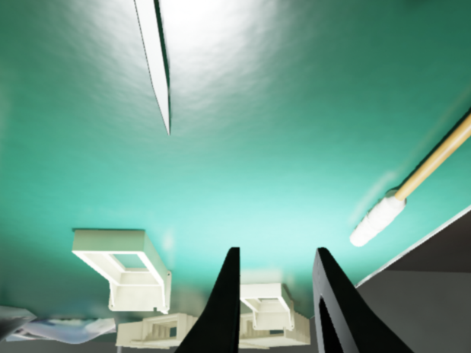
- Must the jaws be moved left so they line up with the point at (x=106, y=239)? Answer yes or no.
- Yes
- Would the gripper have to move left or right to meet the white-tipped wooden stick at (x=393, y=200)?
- Right
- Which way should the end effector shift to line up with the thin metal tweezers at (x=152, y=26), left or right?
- Left
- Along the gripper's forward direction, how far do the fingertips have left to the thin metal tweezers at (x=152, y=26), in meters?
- 0.034 m
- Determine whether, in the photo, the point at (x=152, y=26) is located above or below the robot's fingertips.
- Above
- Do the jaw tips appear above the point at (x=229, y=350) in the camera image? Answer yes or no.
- Yes
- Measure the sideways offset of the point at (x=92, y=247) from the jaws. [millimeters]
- 122 mm to the left
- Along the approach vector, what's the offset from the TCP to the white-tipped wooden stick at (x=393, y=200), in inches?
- 3.2 in
